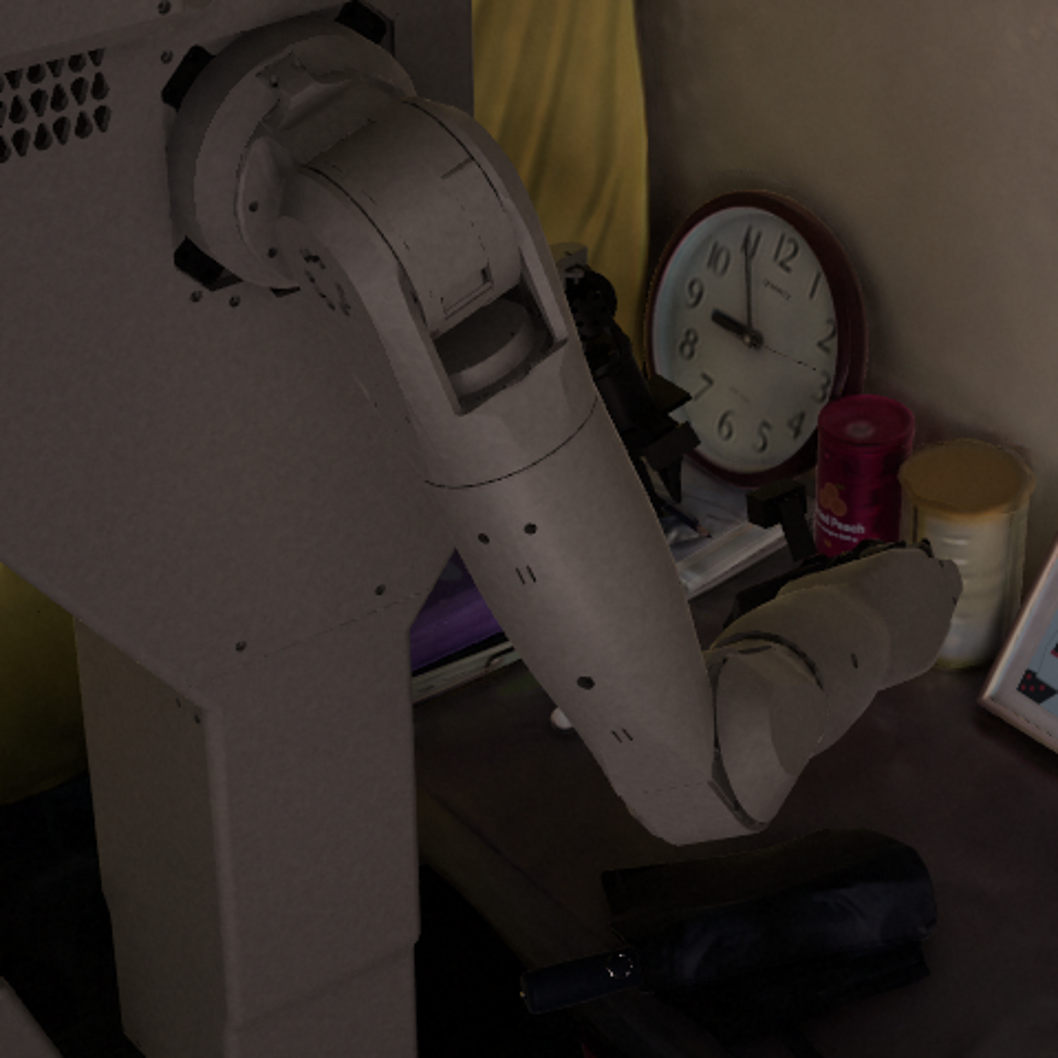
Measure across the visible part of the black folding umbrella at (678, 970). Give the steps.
True size ≈ 31.0 cm
Edges: (524, 1000), (936, 921)
Size in the image = sqrt((936 - 524)^2 + (1000 - 921)^2) = 420 px
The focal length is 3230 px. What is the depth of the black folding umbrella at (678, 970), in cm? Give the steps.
Distance = focal length * true size / size in the image = 3230 * 31.0 / 420 = 238.4 cm
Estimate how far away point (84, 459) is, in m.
1.88
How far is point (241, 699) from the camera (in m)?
2.04
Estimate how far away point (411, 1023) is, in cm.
230.5
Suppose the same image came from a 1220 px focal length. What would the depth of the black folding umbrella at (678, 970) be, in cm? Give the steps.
Distance = focal length * true size / size in the image = 1220 * 31.0 / 420 = 90.0 cm
